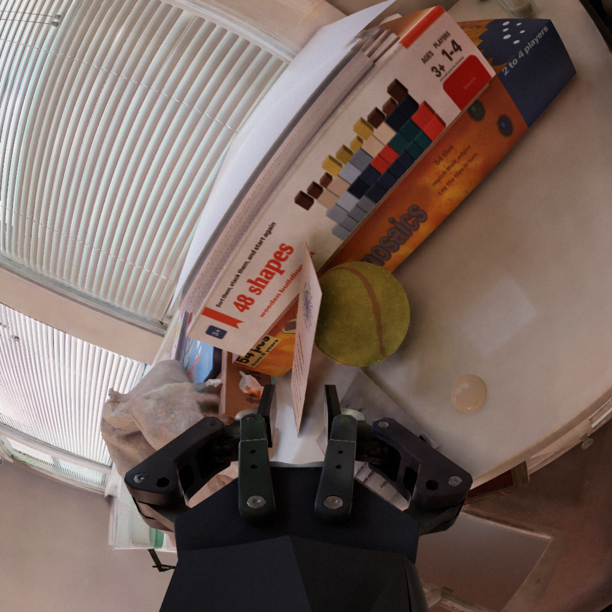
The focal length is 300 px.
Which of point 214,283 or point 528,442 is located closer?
point 528,442

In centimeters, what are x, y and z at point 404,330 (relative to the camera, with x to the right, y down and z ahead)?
(5.5, 1.4, 16.0)

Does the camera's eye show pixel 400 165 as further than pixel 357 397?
No

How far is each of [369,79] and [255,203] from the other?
90 mm

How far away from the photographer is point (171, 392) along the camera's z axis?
0.769 feet

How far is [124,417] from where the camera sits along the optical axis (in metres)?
0.212

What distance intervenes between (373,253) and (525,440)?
0.145 metres

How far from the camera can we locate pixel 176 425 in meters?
0.202

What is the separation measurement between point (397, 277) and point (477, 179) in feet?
0.295

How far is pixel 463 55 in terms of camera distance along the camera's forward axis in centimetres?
10.1

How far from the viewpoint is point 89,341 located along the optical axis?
0.609 meters

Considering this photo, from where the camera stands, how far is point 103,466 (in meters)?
1.272

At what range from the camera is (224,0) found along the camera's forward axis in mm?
228

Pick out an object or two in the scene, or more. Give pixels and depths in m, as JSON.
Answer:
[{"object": "yellow tennis ball", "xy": [368, 311], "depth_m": 0.147}, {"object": "card", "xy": [309, 296], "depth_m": 0.157}, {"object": "glossy beige disc", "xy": [470, 390], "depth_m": 0.123}, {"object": "papers", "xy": [288, 132], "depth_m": 0.136}]

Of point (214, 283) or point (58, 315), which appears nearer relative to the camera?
point (214, 283)

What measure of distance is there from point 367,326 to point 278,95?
0.732 feet

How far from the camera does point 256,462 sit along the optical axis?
0.101 meters

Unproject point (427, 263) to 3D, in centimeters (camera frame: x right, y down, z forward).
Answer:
(8.1, -2.8, 18.6)
